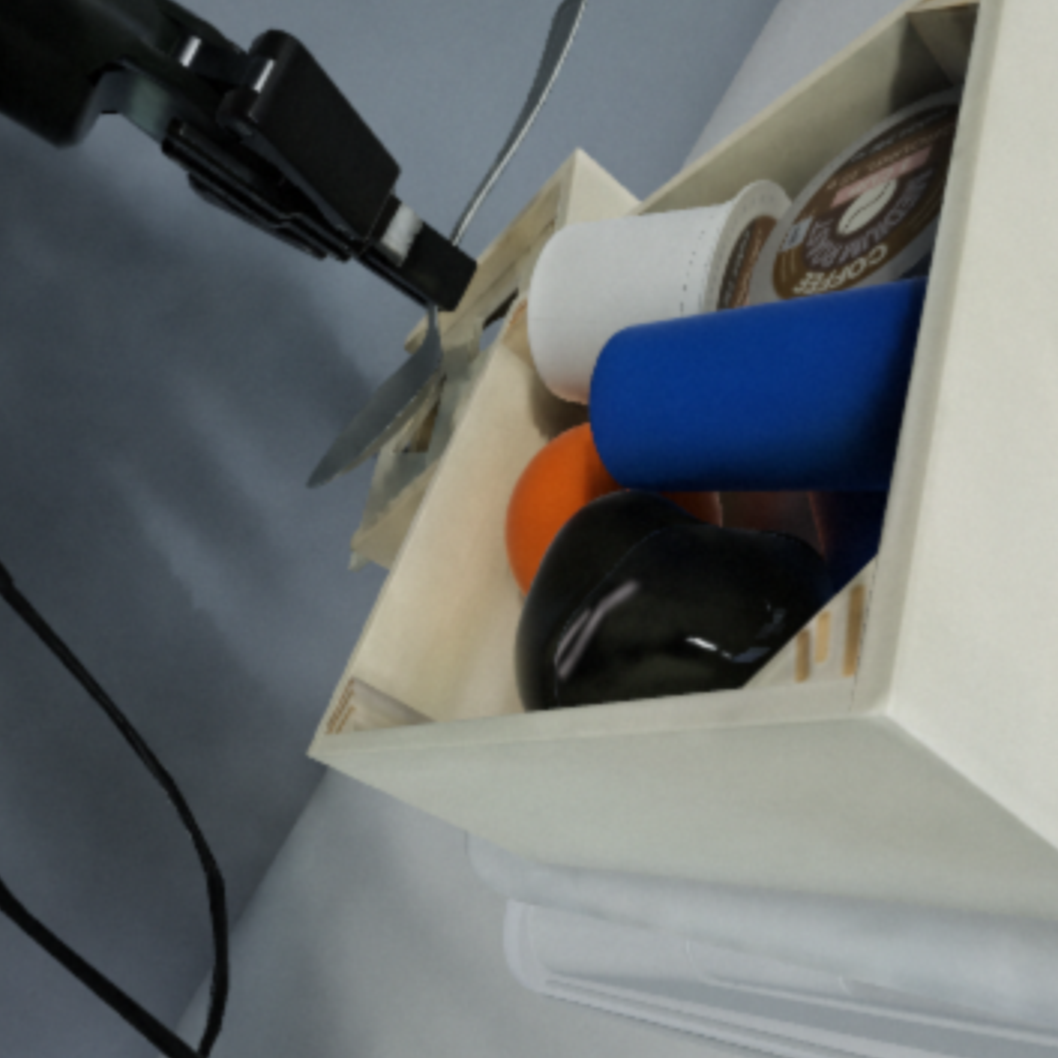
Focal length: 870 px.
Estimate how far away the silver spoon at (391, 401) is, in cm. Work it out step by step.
Actual size ≈ 6.9 cm
Opposite edges: (342, 476), (440, 329)
Apparent size = √((440 − 342)² + (476 − 329)²) = 177 px
Distance from the camera = focal length × actual size ÷ apparent size = 870 × 6.9 ÷ 177 = 33.9 cm
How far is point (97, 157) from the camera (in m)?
0.488
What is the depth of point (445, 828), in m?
0.506
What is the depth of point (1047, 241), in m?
0.115
